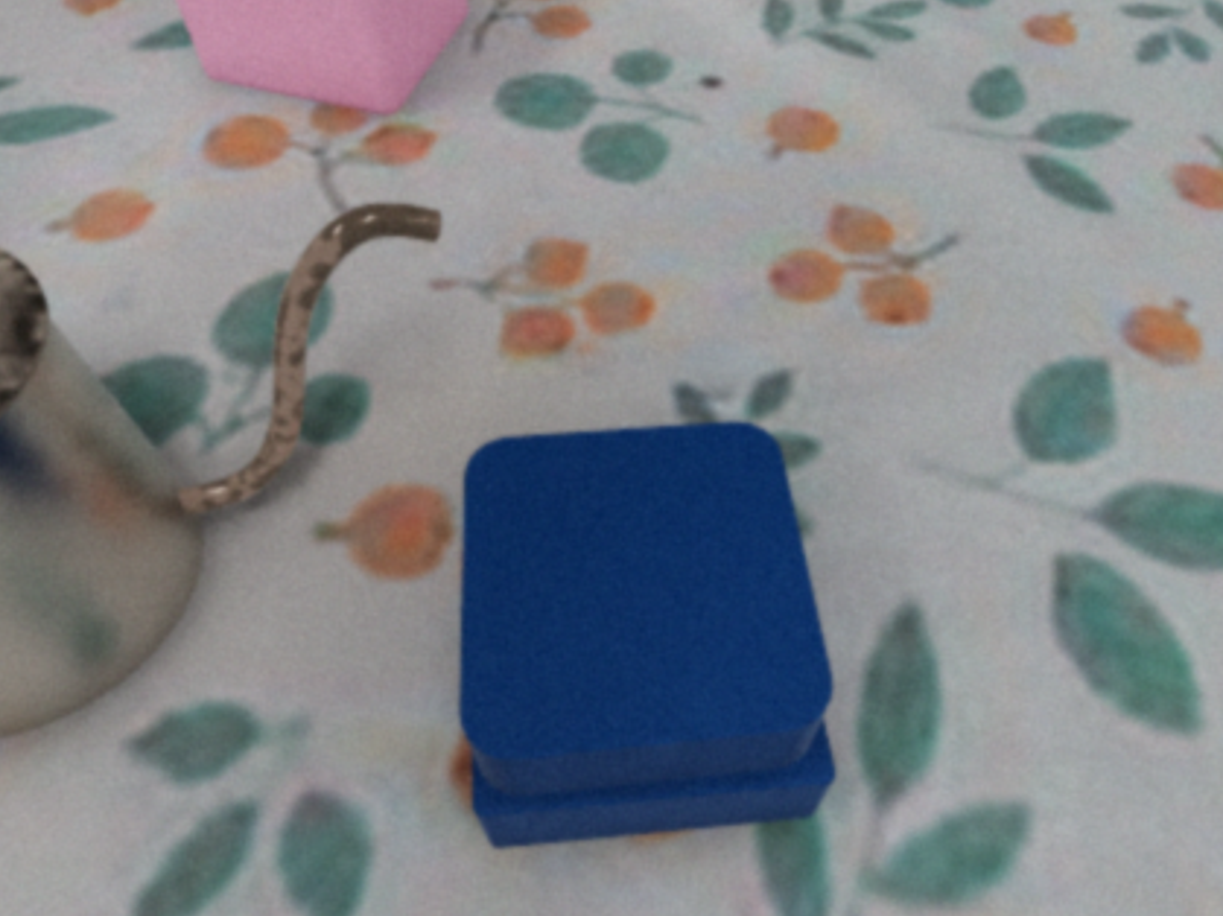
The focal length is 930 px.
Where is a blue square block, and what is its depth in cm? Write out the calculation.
Pixel: (690, 576)
Edge pixels: (619, 429), (658, 831)
Size in pixels = √((658 - 619)² + (831 - 429)²) = 404 px
Actual size ≈ 7.8 cm
Depth = focal length × actual size / size in pixels = 930 × 7.8 / 404 = 18.0 cm
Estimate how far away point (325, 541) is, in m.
0.221
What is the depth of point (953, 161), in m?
0.318
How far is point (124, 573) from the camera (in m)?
0.187
